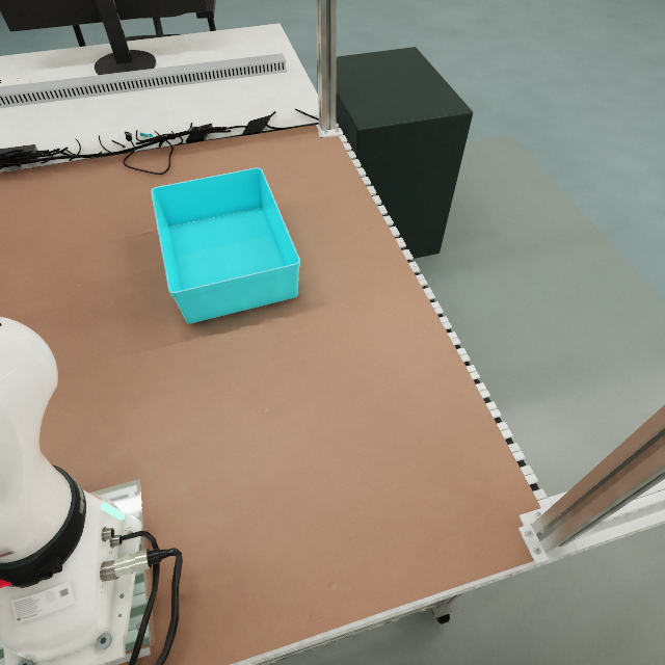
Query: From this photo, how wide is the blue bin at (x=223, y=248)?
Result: approx. 0.249 m
